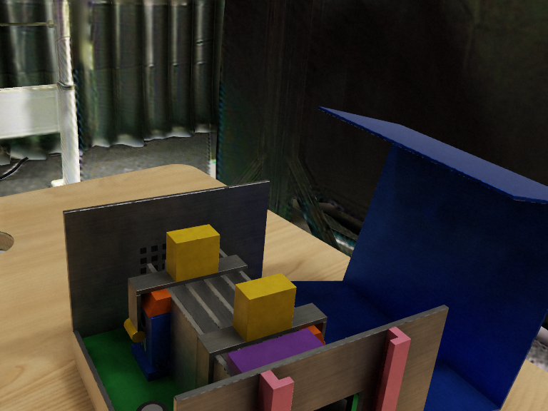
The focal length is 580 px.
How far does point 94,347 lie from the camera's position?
1.124ft

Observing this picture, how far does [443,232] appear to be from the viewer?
37.8 cm

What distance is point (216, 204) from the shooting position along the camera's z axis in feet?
1.19

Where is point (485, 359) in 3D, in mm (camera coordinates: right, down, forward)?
(127, 93, 347)

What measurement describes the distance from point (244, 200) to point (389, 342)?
0.16 metres

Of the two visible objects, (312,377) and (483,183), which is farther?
(483,183)

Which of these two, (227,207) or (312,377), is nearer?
(312,377)

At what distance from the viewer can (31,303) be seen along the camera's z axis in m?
0.41

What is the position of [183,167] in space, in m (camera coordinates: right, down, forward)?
(-0.104, -0.044, 0.665)

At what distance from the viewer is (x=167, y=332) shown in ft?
1.03

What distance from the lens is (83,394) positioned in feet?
1.09

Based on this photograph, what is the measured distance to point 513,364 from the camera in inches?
13.09

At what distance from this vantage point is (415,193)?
399 millimetres

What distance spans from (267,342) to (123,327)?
131 millimetres

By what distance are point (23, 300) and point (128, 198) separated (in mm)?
185

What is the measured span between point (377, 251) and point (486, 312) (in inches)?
3.84

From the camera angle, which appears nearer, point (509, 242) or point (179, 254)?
point (179, 254)
